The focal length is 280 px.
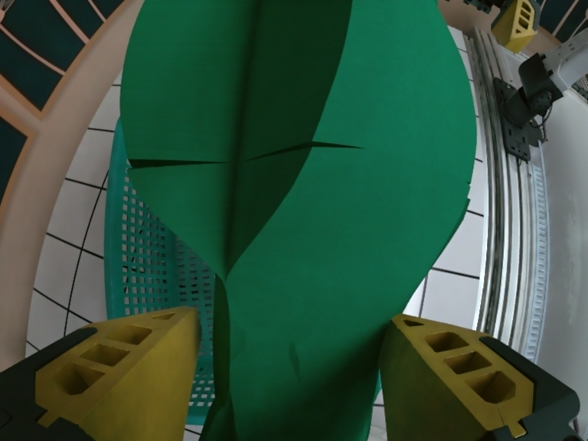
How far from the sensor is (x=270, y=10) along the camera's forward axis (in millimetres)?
61

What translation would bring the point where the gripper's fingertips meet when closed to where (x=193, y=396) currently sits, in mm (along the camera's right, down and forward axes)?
(-130, 195, 212)

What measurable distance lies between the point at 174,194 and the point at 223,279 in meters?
0.03

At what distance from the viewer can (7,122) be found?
22.0 cm

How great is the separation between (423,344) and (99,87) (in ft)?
1.91

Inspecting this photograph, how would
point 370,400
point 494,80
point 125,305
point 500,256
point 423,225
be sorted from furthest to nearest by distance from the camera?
point 494,80 → point 500,256 → point 125,305 → point 370,400 → point 423,225

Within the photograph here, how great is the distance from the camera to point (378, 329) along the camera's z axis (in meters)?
0.08

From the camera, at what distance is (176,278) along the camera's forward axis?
33.6 cm

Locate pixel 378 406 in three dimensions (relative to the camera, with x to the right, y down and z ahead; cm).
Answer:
(11.3, 24.9, 30.6)

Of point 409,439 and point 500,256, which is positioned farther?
point 500,256

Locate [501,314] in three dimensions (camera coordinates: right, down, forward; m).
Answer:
(0.334, 0.151, 0.347)

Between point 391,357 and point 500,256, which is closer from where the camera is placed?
point 391,357

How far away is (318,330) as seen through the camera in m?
0.07

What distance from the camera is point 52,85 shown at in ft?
0.92

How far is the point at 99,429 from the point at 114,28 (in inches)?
23.23

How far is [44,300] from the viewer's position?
1.041ft

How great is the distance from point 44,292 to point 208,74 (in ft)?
1.60

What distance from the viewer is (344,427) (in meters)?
0.08

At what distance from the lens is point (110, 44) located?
1.209 ft

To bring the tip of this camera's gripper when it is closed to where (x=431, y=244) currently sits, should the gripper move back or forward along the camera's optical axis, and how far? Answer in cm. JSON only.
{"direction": "back", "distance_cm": 2.0}

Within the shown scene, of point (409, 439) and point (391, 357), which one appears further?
point (391, 357)

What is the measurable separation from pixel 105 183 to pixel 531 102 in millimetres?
734

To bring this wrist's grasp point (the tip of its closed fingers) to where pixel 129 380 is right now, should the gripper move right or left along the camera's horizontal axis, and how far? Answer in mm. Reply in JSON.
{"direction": "left", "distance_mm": 31}

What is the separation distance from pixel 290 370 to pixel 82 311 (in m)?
0.41

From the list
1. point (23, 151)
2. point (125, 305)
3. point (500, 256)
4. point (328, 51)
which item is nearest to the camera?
point (328, 51)

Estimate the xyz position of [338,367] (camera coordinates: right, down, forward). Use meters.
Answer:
(0.013, 0.044, 0.076)

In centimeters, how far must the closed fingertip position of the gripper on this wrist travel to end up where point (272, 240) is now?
4.6
